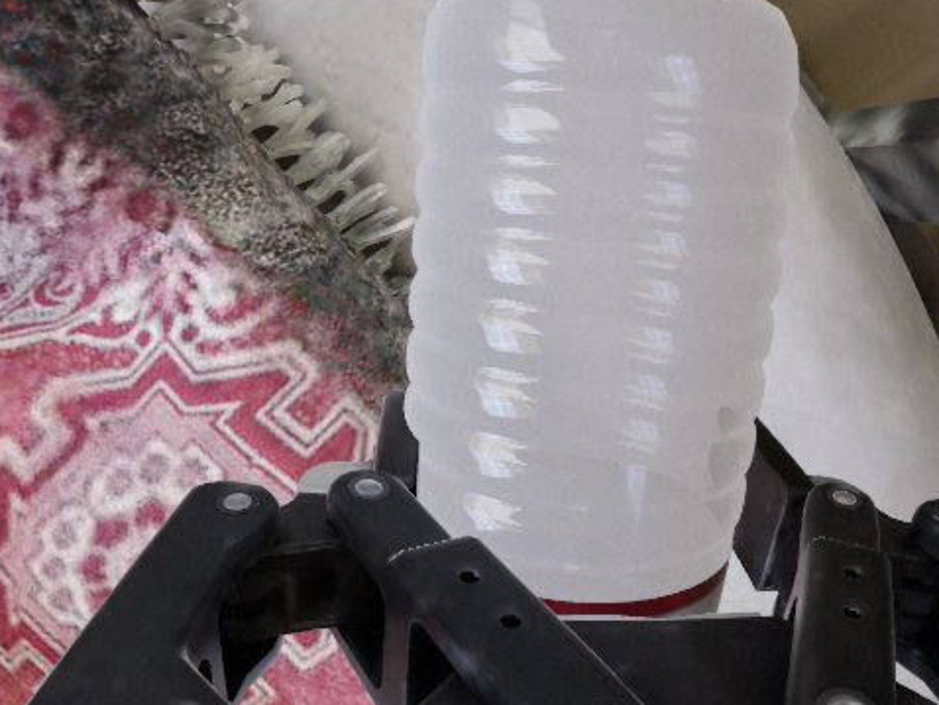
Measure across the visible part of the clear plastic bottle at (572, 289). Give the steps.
Actual size ≈ 5.9 cm
Endpoints: (412, 279), (771, 302)
Size in pixels = √((771 − 412)² + (302 − 279)²) = 360 px
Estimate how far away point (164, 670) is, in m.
0.08
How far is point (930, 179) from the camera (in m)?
0.50
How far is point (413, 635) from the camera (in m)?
0.09
